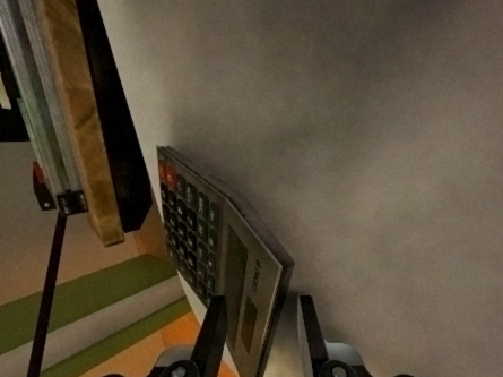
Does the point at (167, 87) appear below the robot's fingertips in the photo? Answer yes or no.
no
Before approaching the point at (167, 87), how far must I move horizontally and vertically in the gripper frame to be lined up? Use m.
0.066 m left, 0.115 m up
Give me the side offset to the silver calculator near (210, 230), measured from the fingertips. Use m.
0.030 m left
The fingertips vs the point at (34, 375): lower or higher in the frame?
higher
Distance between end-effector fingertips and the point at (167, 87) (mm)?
156 mm
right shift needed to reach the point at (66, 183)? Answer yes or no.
no
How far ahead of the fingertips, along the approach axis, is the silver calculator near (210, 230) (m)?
0.028 m
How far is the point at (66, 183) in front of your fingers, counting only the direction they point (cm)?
29.4 cm
